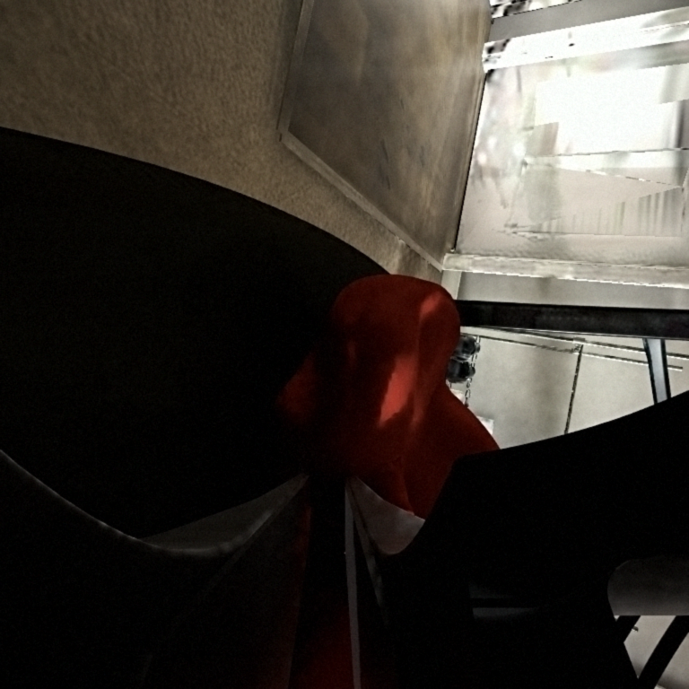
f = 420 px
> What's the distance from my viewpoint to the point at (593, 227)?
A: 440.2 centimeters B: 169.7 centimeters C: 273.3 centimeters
B
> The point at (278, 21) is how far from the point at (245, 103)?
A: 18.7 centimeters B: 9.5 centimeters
A
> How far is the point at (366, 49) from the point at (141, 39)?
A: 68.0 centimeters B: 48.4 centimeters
A
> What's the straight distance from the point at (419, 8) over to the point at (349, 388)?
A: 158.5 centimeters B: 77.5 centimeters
A
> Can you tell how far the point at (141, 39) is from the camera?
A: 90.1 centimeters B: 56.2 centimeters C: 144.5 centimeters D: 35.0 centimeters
B
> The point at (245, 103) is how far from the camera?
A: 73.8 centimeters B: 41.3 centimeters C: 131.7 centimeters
A
